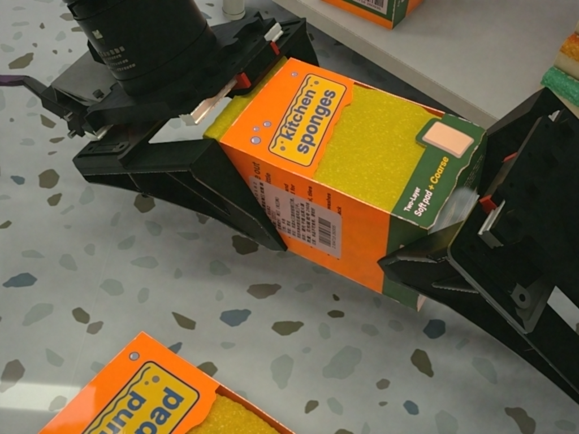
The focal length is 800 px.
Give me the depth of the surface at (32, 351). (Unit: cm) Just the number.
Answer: 46.1
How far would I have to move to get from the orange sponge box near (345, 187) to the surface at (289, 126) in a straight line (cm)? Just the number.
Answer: 4.7
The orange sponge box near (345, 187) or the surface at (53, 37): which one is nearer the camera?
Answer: orange sponge box near (345, 187)
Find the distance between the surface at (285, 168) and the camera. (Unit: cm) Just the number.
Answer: 38.0
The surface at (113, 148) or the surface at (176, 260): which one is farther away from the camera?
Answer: surface at (176, 260)
